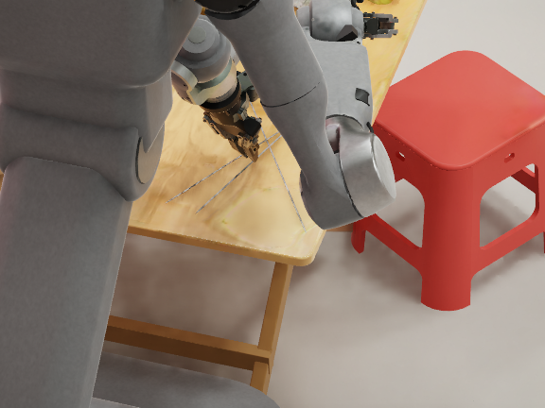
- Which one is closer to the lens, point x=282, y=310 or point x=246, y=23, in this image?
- point x=246, y=23
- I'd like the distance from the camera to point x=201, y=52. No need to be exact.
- ~3.1 m
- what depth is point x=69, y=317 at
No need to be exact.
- ~2.9 m
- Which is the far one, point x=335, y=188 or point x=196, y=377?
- point x=196, y=377
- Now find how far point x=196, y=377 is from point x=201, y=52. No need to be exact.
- ~0.6 m
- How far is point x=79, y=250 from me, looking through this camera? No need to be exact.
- ~2.9 m
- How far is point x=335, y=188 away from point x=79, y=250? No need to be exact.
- ~0.3 m
